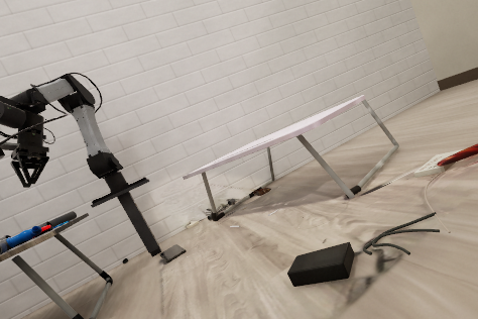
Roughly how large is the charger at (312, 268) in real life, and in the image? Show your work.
Actual size ~ 11.8 cm
Endpoints: (287, 275), (353, 258)
Size in the image = sqrt((353 - 287)**2 + (275 - 258)**2) = 68 px
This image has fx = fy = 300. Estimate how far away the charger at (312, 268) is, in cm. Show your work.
Distance = focal length * actual size / size in the image = 300 * 11.8 / 68 = 52.1 cm
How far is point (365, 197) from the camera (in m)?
0.789
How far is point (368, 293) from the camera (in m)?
0.430
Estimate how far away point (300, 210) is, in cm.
92.3
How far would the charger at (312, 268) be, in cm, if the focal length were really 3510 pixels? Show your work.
Distance = focal length * actual size / size in the image = 3510 * 11.8 / 68 = 609.1 cm
